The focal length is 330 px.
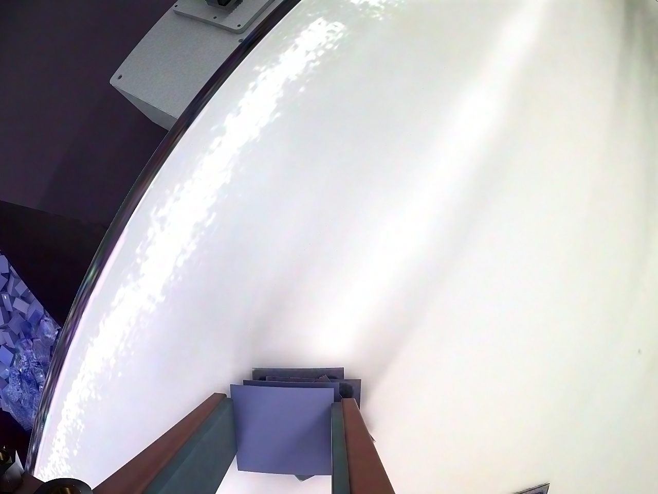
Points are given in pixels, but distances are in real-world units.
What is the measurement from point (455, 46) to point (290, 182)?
0.314 feet

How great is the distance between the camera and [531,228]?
11.4 centimetres

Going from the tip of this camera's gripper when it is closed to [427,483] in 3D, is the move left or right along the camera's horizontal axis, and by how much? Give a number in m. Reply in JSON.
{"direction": "right", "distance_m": 0.054}

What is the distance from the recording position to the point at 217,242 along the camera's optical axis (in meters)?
0.113

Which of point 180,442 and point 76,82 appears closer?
point 180,442

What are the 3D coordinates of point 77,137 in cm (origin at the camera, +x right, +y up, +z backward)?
(-89.9, 39.2, -90.1)

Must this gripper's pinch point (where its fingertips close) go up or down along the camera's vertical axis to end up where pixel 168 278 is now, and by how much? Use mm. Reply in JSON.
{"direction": "up", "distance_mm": 45}

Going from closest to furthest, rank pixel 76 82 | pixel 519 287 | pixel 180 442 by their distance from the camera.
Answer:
1. pixel 180 442
2. pixel 519 287
3. pixel 76 82

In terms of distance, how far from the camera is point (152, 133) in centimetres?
90.0

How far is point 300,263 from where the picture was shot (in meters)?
0.113

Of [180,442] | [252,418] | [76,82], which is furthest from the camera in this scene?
[76,82]

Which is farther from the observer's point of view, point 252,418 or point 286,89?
point 286,89

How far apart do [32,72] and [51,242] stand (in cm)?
118.5

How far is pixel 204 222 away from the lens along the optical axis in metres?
0.114

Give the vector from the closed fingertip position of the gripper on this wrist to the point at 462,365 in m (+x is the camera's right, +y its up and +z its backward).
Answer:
(0.064, 0.013, -0.018)

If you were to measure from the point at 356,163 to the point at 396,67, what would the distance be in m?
0.047

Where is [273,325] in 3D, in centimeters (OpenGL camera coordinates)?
(-1.9, -2.7, -11.1)

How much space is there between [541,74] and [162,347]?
0.203 meters

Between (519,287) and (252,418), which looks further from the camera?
(519,287)

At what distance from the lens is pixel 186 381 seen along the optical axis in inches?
4.29

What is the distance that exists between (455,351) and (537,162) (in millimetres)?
84

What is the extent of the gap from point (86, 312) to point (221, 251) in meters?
0.068

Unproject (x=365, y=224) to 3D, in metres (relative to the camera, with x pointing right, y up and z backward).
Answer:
(0.013, 0.008, -0.114)

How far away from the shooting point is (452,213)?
0.114 m

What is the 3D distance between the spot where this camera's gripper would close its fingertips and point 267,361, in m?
0.026

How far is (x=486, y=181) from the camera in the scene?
4.55 inches

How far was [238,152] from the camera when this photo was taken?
116 mm
